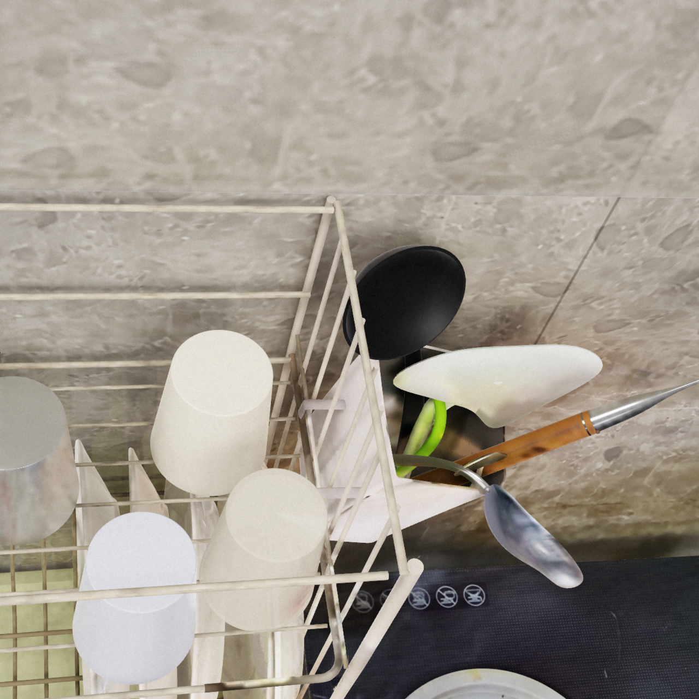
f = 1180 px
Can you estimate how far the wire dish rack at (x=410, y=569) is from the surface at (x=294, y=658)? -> 0.241m
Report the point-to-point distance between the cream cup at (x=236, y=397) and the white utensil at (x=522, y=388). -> 0.185m
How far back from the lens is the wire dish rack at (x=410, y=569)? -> 0.542m
